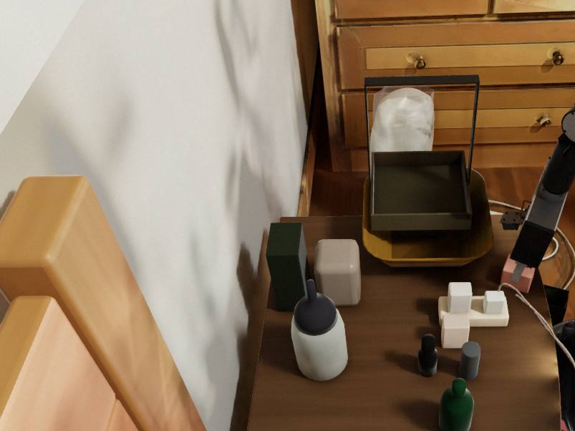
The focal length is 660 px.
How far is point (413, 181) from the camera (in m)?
1.20
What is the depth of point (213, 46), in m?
0.96
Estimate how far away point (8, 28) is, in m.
0.45
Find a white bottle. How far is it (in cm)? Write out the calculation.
Pixel: (317, 344)
Edges: (291, 332), (344, 327)
Apparent size = √((344 - 291)² + (332 - 327)²) = 53 px
Real size ≈ 7.7 cm
Depth = focal length × real size / apparent size = 660 × 7.7 / 53 = 95.9 cm
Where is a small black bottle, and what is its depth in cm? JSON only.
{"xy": [428, 364], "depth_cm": 98.6}
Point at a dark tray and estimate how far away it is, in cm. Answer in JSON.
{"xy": [432, 180], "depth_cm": 120.0}
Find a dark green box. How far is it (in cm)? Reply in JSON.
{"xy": [291, 240], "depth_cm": 102.1}
